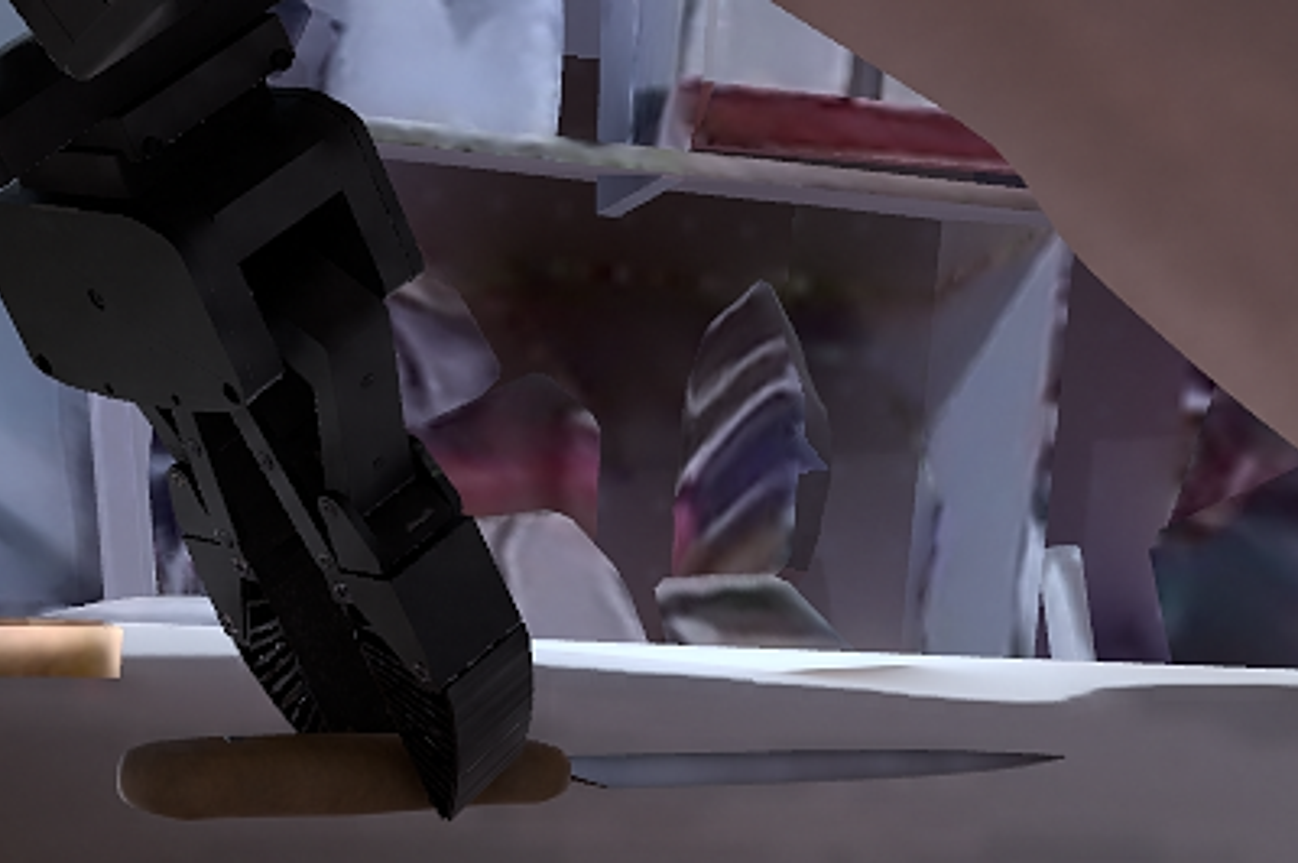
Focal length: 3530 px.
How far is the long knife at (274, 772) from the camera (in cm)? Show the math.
Physical size ≈ 1.9 cm
Edge pixels: (274, 733), (276, 817)
Size in the image = sqrt((276 - 274)^2 + (817 - 733)^2) = 84 px
Distance from the camera = focal length * physical size / size in the image = 3530 * 1.9 / 84 = 79.8 cm
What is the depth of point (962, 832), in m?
1.08
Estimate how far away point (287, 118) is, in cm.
73.0
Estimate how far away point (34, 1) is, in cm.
65.7
